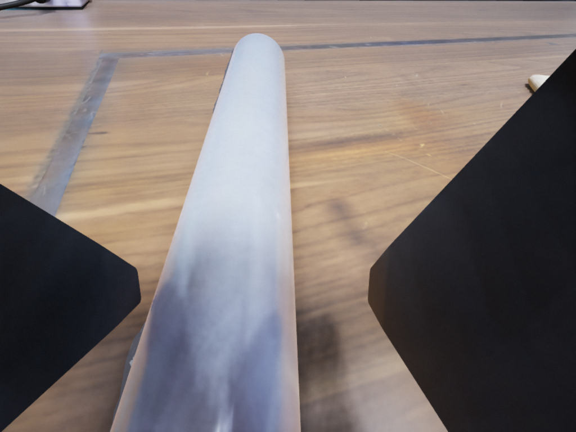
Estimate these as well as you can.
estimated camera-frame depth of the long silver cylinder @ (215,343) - 2.4 inches
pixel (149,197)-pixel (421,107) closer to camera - pixel (149,197)
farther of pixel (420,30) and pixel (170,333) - pixel (420,30)
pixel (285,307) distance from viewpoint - 3.1 inches
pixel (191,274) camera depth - 2.9 inches
